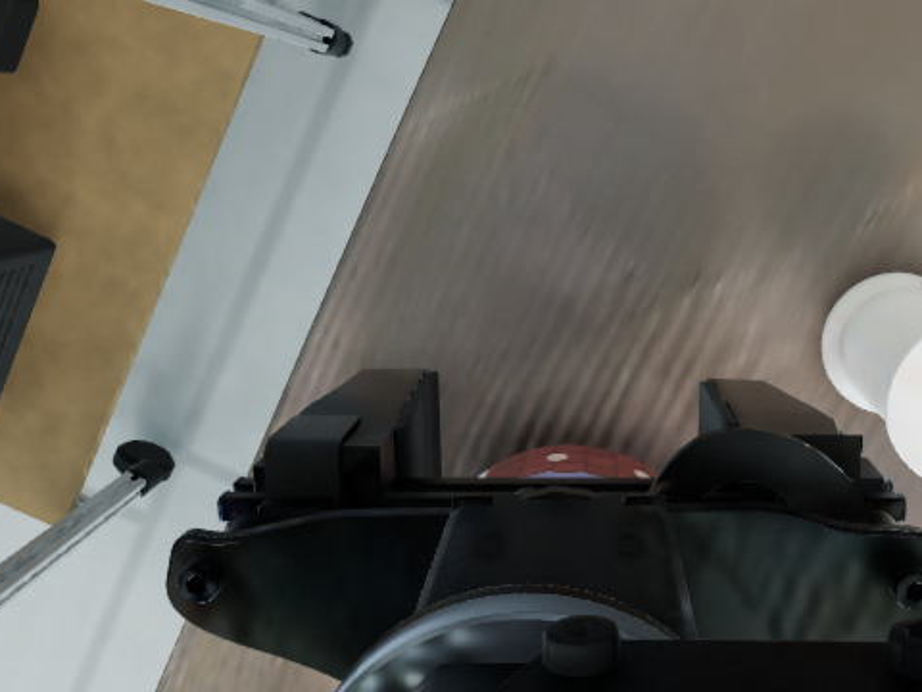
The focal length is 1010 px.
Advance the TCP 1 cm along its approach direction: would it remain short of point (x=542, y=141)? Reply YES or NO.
YES
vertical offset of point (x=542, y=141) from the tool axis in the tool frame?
up 5.4 cm
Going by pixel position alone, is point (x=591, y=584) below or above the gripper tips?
below
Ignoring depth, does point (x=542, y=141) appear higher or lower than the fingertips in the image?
higher
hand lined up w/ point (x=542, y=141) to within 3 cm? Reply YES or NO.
NO
